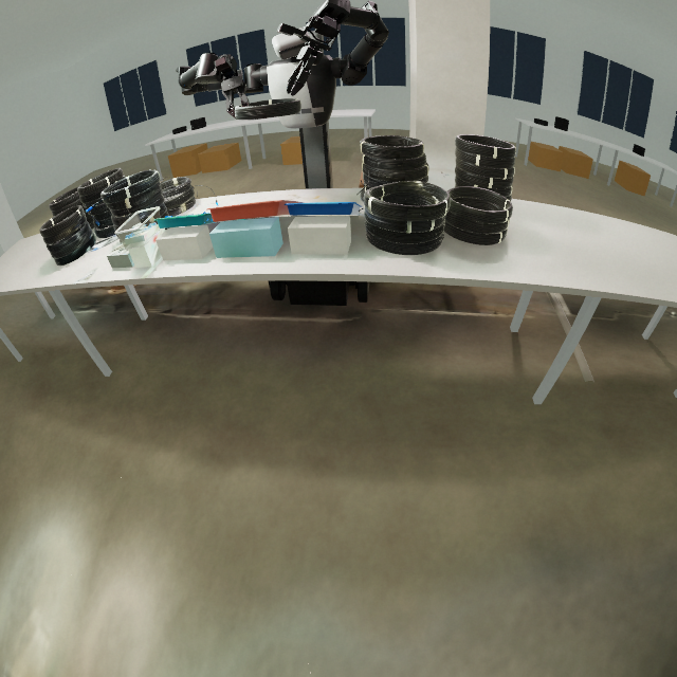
> I want to know how far point column 364, row 169 is from the camera. Measure in mm.
1144 mm.
> I want to know how far the ring at pixel column 394, row 148 is from the camera. Measure in mm.
1012 mm.
> I want to know how far the black cable coil at pixel column 184, row 187 is from the camera. Measure in mm.
1377 mm.
> I want to know how far point column 200, row 229 is from the camera. Measure in mm.
1052 mm.
> I want to know how far point column 322, row 122 is from the camera. Measure in mm.
1305 mm.
